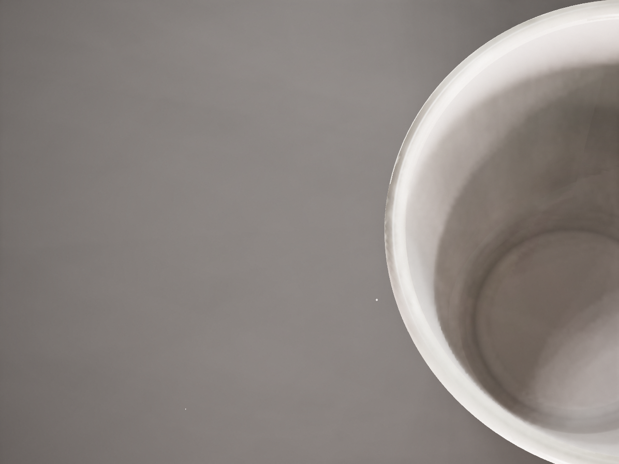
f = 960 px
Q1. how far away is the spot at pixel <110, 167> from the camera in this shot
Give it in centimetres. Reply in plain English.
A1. The spot at pixel <110, 167> is at a depth of 32.1 centimeters.

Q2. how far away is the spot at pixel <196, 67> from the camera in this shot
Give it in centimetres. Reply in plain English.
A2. The spot at pixel <196, 67> is at a depth of 32.4 centimeters.

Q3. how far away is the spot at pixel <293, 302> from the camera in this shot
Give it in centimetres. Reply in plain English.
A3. The spot at pixel <293, 302> is at a depth of 30.0 centimeters.

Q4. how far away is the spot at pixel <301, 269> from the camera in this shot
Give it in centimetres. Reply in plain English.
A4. The spot at pixel <301, 269> is at a depth of 30.2 centimeters.

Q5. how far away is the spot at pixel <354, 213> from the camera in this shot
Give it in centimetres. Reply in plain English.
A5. The spot at pixel <354, 213> is at a depth of 30.3 centimeters.

